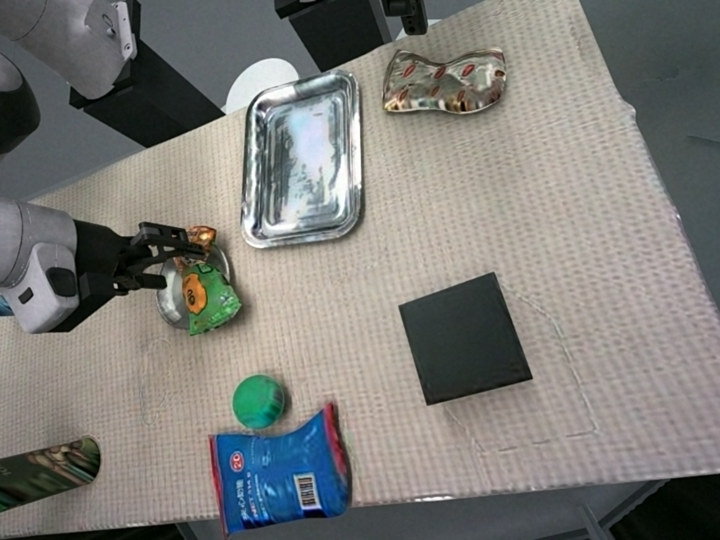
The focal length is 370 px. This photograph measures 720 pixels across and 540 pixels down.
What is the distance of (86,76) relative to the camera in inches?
28.47

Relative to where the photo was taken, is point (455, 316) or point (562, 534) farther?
point (562, 534)

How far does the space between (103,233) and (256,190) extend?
0.227 metres

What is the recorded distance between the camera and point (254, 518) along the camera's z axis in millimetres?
453

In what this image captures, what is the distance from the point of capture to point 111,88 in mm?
753

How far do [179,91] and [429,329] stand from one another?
2.853 feet

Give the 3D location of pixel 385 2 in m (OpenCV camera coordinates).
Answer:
(0.021, -0.220, 0.306)

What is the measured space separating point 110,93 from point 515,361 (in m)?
0.906

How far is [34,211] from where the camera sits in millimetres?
365

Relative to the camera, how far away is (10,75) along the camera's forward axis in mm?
317

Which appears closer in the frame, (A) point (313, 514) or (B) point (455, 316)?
(B) point (455, 316)

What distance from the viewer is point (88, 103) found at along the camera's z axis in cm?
79.0

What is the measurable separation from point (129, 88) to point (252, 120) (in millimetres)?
354

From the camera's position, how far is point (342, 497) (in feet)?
1.428

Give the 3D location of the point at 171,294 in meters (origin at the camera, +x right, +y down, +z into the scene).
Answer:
(-0.308, 0.041, 0.609)

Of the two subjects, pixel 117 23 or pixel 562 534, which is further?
pixel 562 534

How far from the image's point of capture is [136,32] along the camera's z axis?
775 millimetres
